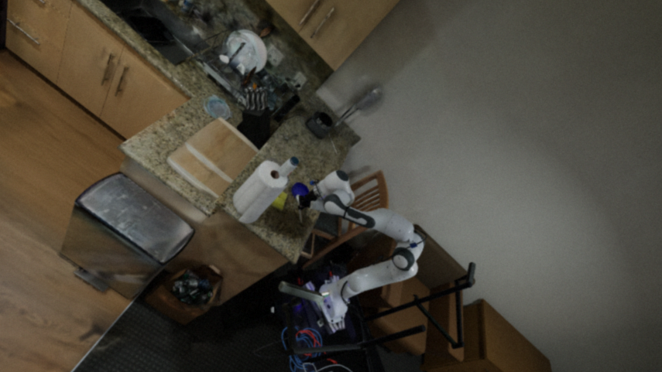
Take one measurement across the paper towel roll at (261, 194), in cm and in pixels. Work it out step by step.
True span ~ 15.2 cm
Edges: (246, 180), (271, 203)
Span in pixels = sqrt((271 - 246)**2 + (203 - 180)**2) = 34 px
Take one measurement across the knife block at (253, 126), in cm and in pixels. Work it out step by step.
True span ~ 21.1 cm
Edges: (253, 109), (253, 144)
Span in pixels = 144 - 109 = 35 px
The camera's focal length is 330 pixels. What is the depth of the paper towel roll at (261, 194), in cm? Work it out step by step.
Distance from the camera = focal length * true span / span in pixels = 330 * 15.2 / 34 = 147.5 cm
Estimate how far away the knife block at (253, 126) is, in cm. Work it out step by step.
Distance from the camera = focal length * true span / span in pixels = 330 * 21.1 / 35 = 198.9 cm
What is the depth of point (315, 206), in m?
1.60
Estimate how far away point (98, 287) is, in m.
1.87
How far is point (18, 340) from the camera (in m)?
1.59
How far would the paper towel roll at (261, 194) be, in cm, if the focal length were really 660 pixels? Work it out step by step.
Distance from the camera = focal length * true span / span in pixels = 660 * 15.2 / 34 = 295.1 cm
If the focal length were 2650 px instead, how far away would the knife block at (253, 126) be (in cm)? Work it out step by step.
Distance from the camera = focal length * true span / span in pixels = 2650 * 21.1 / 35 = 1597.6 cm
